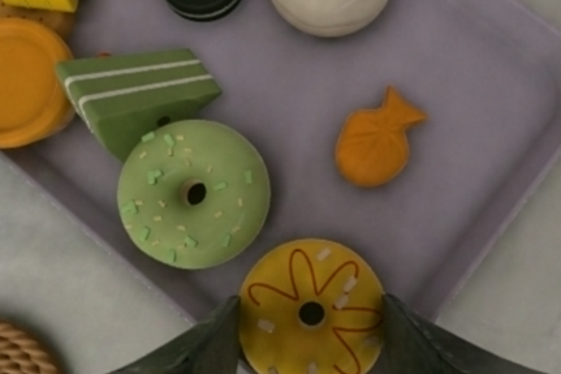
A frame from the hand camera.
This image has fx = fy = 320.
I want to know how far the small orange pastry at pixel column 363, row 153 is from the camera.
~14.8 centimeters
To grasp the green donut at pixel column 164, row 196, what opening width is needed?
~6.6 centimeters
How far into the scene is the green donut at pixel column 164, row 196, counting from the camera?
~13.8 centimeters
